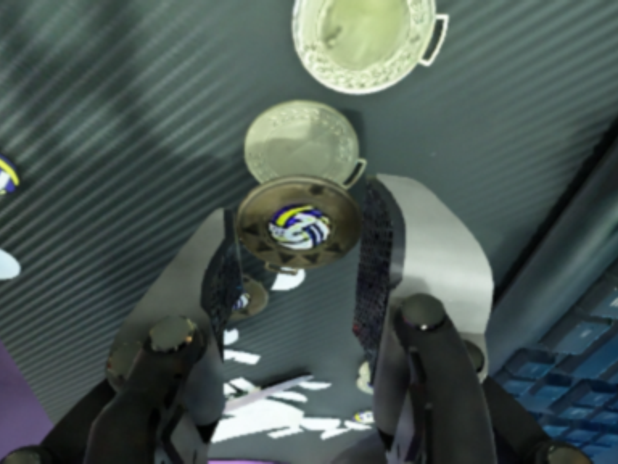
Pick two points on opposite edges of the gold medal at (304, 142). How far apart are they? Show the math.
True span ≈ 3.6 cm
Edges: (244, 138), (358, 147)
Apparent span = √((358 - 244)² + (147 - 138)²) = 114 px
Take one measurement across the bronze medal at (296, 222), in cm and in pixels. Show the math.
True span ≈ 3.8 cm
Edges: (241, 240), (358, 203)
Apparent span = √((358 - 241)² + (240 - 203)²) = 123 px
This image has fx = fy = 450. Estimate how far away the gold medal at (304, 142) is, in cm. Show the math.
Distance = focal length × true span / apparent span = 450 × 3.6 / 114 = 14.2 cm
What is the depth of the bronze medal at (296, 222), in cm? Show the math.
Distance = focal length × true span / apparent span = 450 × 3.8 / 123 = 13.9 cm
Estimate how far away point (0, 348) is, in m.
1.018
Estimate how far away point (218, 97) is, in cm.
13.2
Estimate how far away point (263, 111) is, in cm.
13.5
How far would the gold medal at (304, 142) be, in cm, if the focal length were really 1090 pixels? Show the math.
Distance = focal length × true span / apparent span = 1090 × 3.6 / 114 = 34.4 cm
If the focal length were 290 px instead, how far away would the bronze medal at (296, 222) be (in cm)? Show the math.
Distance = focal length × true span / apparent span = 290 × 3.8 / 123 = 9.0 cm
